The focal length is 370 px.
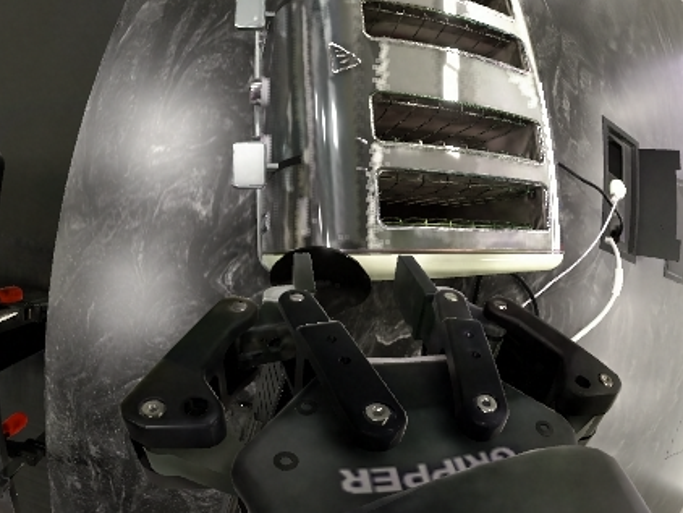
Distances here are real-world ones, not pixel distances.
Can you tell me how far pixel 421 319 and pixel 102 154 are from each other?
0.356m

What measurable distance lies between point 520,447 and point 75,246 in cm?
40.2

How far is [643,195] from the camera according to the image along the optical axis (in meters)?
0.516

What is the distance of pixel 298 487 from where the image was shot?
0.194 ft

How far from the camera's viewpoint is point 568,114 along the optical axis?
0.475m

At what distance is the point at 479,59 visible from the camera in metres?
0.229

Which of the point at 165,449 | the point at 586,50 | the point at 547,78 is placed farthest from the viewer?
the point at 586,50

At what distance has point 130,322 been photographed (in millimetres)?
332

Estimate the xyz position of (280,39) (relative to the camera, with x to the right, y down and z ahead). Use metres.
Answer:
(-0.037, -0.151, 0.226)

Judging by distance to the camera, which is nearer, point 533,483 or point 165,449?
point 533,483

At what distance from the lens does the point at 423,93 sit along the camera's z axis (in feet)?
0.716

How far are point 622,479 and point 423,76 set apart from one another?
233 millimetres

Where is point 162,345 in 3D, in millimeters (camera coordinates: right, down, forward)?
(-180, 91, 340)

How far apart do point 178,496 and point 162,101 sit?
44.9cm

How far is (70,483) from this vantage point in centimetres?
30.7

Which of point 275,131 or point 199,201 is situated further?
point 199,201

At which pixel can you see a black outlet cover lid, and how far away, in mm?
(656, 220), 494 mm

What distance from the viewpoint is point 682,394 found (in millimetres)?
614
